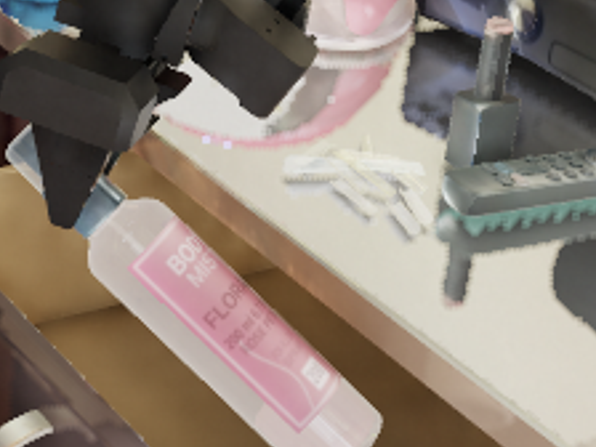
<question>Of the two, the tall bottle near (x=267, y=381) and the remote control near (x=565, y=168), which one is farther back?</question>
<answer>the remote control</answer>
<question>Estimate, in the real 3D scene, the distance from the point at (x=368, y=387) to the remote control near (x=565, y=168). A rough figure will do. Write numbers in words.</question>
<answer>nine inches</answer>
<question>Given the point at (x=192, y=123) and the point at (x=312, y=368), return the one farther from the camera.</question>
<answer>the point at (x=192, y=123)</answer>
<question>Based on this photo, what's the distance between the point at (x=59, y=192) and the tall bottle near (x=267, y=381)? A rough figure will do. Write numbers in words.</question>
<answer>five inches</answer>
